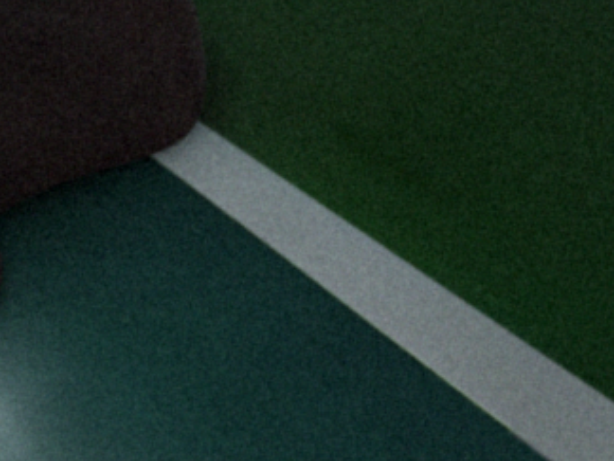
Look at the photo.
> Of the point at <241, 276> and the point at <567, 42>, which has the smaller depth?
point at <241, 276>
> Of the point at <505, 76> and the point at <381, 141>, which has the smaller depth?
point at <381, 141>
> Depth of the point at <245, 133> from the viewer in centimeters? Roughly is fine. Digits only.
32
